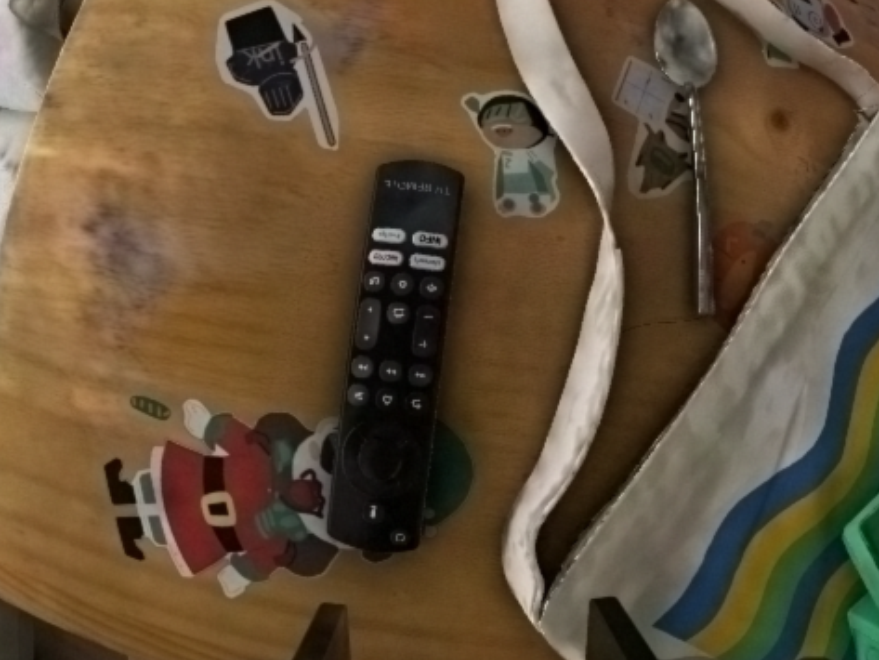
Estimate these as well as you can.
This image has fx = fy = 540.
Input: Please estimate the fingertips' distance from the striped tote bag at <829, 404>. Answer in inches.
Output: 8.6
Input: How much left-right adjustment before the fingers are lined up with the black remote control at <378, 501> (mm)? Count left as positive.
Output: 31
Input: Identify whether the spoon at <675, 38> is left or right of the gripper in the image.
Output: right
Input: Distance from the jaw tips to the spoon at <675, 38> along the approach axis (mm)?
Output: 117
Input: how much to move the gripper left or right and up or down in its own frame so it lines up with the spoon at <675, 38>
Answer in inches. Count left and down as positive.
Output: (-4.5, -8.7)
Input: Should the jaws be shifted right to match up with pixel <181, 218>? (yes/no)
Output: No
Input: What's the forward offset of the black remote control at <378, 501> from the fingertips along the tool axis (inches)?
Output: 3.2
